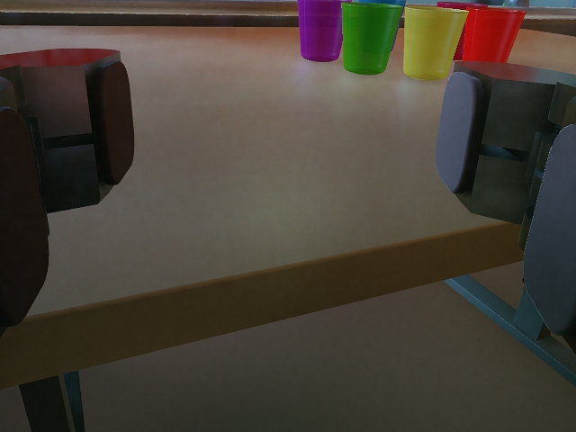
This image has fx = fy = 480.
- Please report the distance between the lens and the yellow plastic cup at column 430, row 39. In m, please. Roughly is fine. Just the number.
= 0.59
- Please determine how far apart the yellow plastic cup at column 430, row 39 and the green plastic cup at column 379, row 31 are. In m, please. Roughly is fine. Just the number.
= 0.06
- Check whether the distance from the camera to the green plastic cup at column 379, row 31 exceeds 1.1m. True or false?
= false
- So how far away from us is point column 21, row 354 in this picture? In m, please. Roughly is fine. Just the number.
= 0.18
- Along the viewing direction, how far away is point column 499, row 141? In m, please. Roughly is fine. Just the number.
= 0.11
